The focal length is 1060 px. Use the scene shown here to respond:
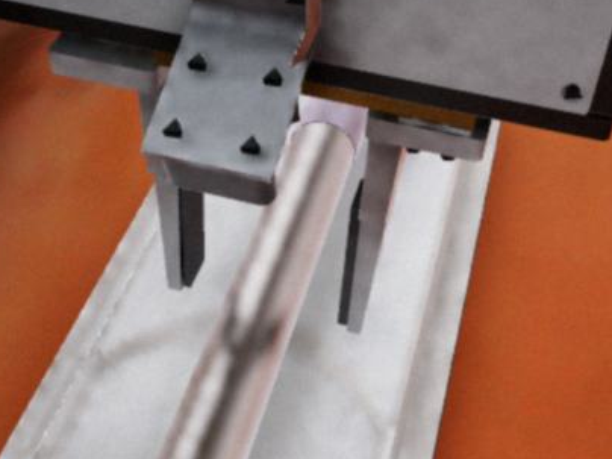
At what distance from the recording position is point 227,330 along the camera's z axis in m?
0.290

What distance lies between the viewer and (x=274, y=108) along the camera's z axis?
211 mm

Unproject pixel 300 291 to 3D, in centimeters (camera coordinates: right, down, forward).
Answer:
(-0.2, 1.8, 31.1)

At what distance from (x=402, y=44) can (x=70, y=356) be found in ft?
0.504

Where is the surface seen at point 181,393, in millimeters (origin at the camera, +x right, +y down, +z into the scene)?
(-36, 47, 305)

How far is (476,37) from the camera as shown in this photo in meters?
0.210

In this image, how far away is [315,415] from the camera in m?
0.302

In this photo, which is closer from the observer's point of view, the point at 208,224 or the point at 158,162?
the point at 158,162

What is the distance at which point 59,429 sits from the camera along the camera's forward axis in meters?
0.293

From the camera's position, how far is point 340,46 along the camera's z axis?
22.0cm

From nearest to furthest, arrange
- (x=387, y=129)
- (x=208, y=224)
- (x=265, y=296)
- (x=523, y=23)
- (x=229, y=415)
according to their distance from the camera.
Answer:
(x=523, y=23) < (x=387, y=129) < (x=229, y=415) < (x=265, y=296) < (x=208, y=224)

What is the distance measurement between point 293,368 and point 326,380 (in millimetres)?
11

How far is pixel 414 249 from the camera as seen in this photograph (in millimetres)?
349

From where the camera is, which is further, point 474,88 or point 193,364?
point 193,364

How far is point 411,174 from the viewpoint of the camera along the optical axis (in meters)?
0.376

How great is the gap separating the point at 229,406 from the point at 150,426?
0.036 metres

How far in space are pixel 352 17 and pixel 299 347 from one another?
0.427 feet
